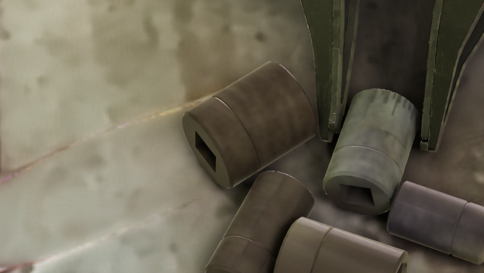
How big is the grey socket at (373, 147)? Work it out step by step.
Physical size ≈ 4.5 cm
Edge pixels: (350, 211), (393, 92)
Size in the image = sqrt((393 - 350)^2 + (211 - 92)^2) = 127 px
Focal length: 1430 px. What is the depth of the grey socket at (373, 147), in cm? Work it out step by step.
Distance from the camera = focal length * physical size / size in the image = 1430 * 4.5 / 127 = 50.7 cm
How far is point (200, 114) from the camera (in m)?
0.50
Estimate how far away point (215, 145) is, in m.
0.49
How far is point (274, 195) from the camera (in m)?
0.49
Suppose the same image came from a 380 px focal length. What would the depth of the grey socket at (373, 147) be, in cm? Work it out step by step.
Distance from the camera = focal length * physical size / size in the image = 380 * 4.5 / 127 = 13.5 cm
